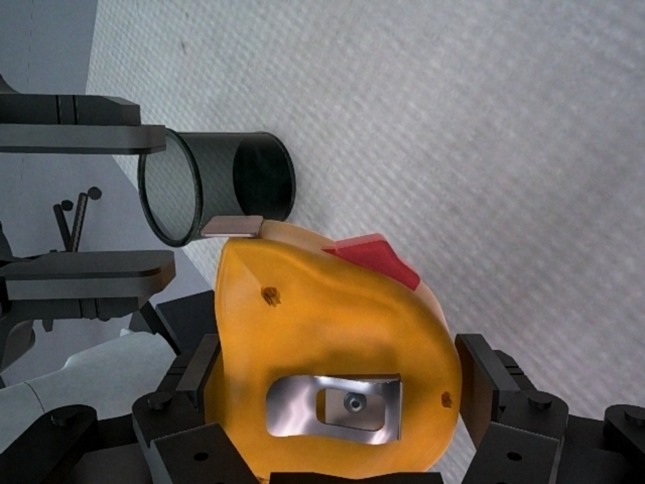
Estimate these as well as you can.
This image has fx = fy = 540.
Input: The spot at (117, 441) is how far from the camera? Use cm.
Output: roughly 11.3 cm
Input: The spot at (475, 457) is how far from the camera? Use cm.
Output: roughly 9.2 cm
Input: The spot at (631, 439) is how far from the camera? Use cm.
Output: roughly 10.6 cm
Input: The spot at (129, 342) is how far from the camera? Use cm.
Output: roughly 62.7 cm
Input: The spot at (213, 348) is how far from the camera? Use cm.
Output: roughly 14.9 cm
